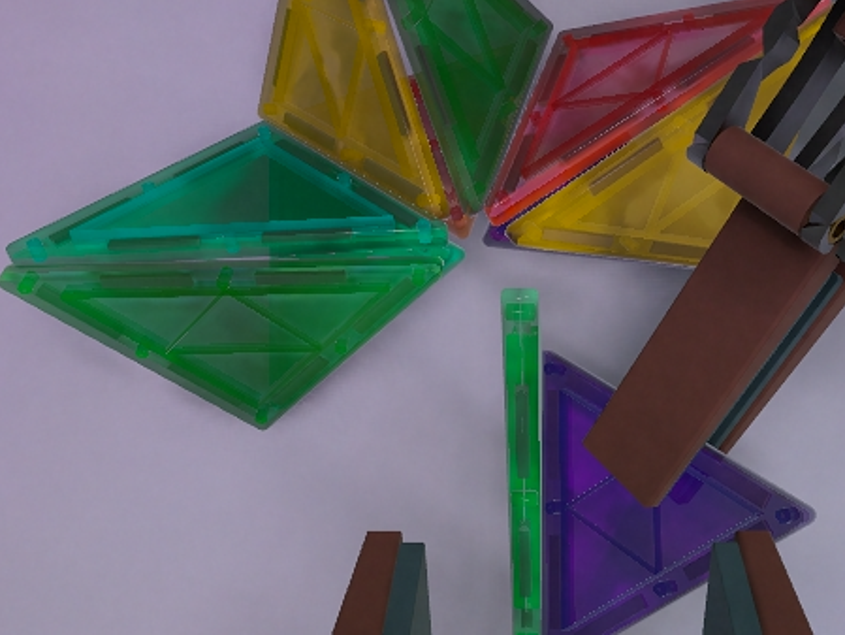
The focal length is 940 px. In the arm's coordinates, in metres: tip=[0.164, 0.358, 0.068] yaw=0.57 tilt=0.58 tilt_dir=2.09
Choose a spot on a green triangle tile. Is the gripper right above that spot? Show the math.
Green triangle tile: at (469, 27)
Spot straight below the gripper: (541, 511)
Offset right in the picture ~ -0.018 m
Offset up in the picture ~ 0.117 m
Picture right, in the arm's axes = (cos(yaw), sin(yaw)) = (cos(0.57), sin(0.57)) = (0.842, 0.540)
Picture up, in the arm's axes = (-sin(yaw), cos(yaw)) = (-0.540, 0.842)
Move = offset right * picture right + offset up * picture up = -0.018 * (0.842, 0.540) + 0.117 * (-0.540, 0.842) = (-0.078, 0.089) m
Goal = tip + move = (0.164, 0.358) + (-0.078, 0.089) = (0.086, 0.447) m
Length of the move = sqrt((-0.078)**2 + 0.089**2) = 0.118 m
Lined up (within 0.02 m)? 0.118 >= 0.02, so no
